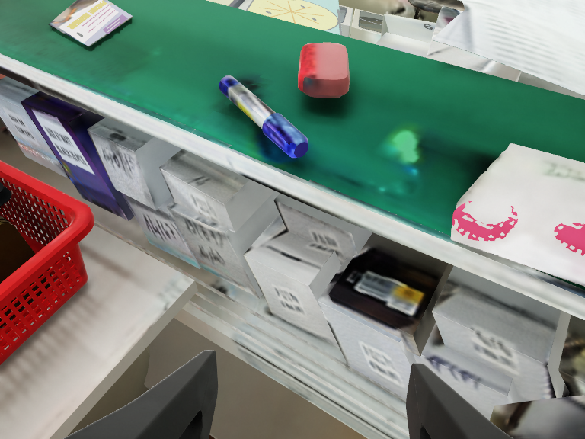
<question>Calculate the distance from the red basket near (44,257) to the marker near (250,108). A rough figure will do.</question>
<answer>17 cm.</answer>
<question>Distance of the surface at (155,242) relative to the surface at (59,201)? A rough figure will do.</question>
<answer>16 cm.</answer>
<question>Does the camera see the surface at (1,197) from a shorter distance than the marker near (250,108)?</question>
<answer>No.</answer>
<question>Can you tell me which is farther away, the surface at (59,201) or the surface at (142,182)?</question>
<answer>The surface at (142,182).</answer>
